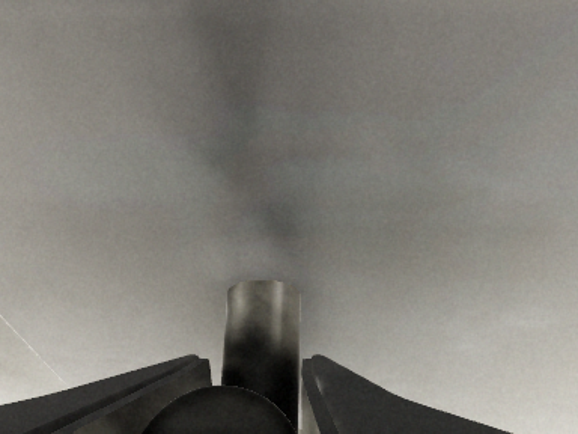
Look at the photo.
If you measured from the camera, would pixel (38, 86) or pixel (289, 330) be closer?
A. pixel (289, 330)
B. pixel (38, 86)
B. pixel (38, 86)
Camera distance of pixel (271, 216)?
A. 3.2 inches
B. 1.8 inches
A. 3.2 inches
i need the depth for pixel (50, 104)
A. 1.3 inches
B. 0.3 inches
C. 0.6 inches
D. 2.5 inches
D. 2.5 inches
Find which of pixel (157, 130) and pixel (243, 338) lies farther from the camera.
A. pixel (243, 338)
B. pixel (157, 130)
A. pixel (243, 338)
Does pixel (217, 232) fall at a range of less than 1.5 inches from the camera?
A. No
B. Yes
A. No
Now find how far pixel (38, 86) is from pixel (50, 104). (in inches)
0.1 inches
